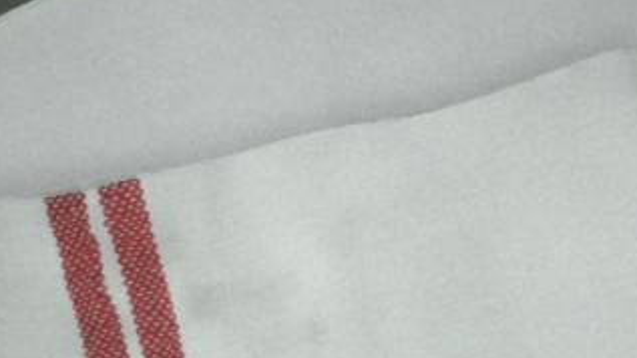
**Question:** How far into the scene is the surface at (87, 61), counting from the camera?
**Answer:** I'd estimate 1.3m.

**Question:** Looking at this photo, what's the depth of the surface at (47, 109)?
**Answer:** I'd estimate 1.3m.

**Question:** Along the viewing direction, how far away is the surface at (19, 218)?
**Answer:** Somewhere near 1.3m.

